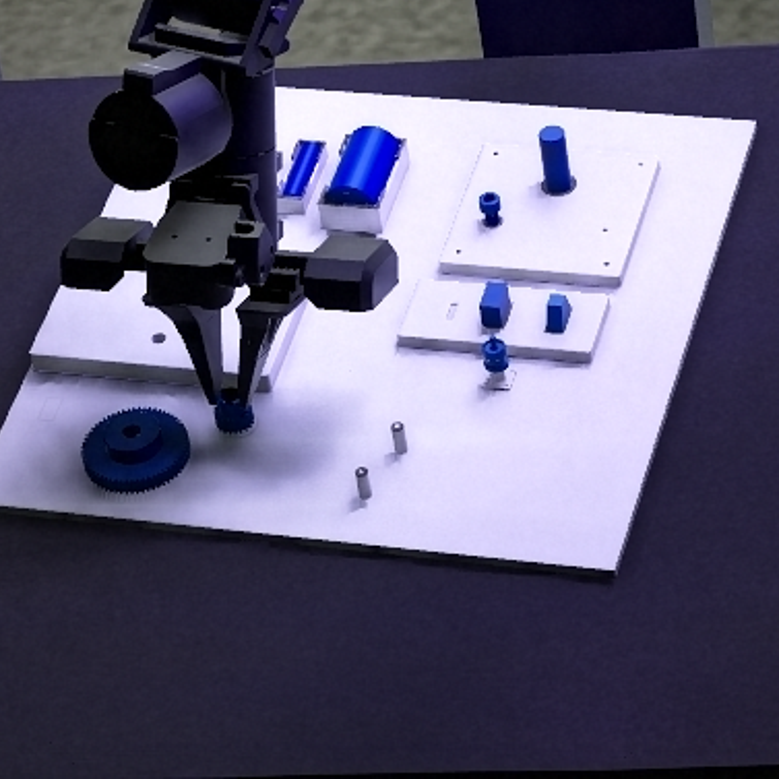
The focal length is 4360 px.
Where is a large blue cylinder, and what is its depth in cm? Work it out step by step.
Location: (375, 156)
Opposite edges: (341, 159), (388, 179)
Size in the image = sqrt((388 - 341)^2 + (179 - 159)^2) = 51 px
Actual size ≈ 3.1 cm
Depth = focal length * actual size / size in the image = 4360 * 3.1 / 51 = 265.0 cm
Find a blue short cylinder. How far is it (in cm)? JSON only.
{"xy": [548, 137], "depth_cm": 259.8}
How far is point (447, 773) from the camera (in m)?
2.314
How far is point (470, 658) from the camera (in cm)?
237.0
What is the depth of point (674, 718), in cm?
231.4
